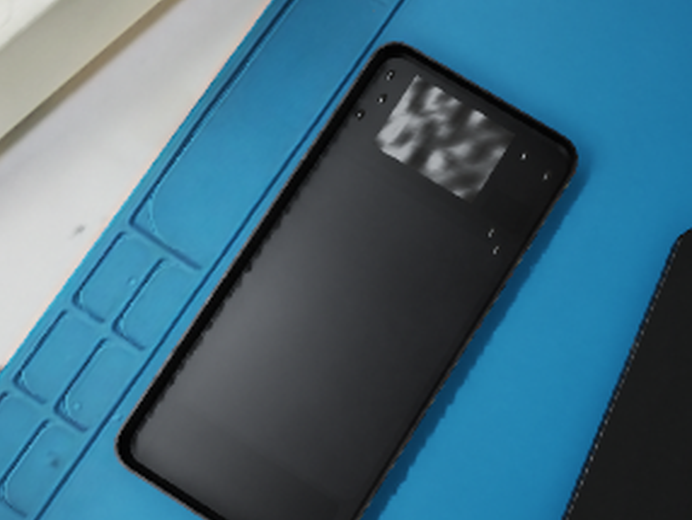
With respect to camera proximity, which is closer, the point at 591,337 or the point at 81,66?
the point at 591,337

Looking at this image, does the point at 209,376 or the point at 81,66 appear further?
the point at 81,66

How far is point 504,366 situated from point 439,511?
4.7 centimetres

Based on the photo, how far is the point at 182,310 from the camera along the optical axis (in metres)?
0.268

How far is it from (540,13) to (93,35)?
0.138 meters

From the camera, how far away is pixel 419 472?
9.84 inches

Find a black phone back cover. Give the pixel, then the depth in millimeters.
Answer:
[371,308], 260 millimeters

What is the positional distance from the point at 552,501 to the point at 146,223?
0.486ft

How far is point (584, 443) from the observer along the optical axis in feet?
0.809

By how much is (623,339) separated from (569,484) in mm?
46

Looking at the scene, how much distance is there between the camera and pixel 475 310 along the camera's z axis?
10.11 inches

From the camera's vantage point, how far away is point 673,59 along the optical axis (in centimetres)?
26.9

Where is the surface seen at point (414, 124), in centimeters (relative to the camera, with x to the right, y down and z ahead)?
(2.2, -4.2, 27.0)

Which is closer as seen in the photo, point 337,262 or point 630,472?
point 630,472

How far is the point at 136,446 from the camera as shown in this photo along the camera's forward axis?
0.850 ft

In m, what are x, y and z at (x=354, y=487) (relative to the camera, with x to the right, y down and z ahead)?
(0.002, 0.066, 0.249)

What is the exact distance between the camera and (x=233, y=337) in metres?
0.263

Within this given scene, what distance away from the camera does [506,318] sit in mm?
257
